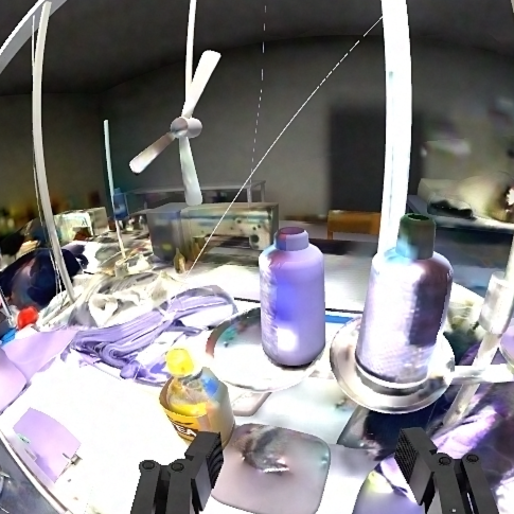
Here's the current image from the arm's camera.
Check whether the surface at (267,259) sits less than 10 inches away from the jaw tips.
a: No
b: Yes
b
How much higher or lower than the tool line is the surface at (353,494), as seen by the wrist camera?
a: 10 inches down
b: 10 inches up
a
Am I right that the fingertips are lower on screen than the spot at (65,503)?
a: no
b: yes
a
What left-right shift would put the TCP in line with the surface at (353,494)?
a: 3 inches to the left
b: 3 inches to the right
b
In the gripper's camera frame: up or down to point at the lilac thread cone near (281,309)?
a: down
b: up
b
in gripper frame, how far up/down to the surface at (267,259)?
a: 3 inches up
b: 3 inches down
a
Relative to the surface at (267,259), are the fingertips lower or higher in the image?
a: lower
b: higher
a
